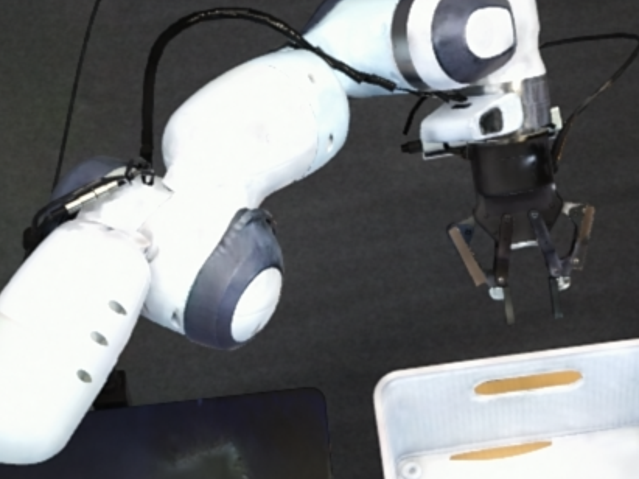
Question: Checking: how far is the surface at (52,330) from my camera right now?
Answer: 3.09 metres

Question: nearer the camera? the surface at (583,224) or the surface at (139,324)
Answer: the surface at (583,224)

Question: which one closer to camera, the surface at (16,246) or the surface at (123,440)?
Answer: the surface at (123,440)

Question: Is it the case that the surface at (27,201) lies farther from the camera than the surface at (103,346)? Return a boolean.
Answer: true

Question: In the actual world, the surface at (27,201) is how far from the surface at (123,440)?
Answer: 1.14 metres

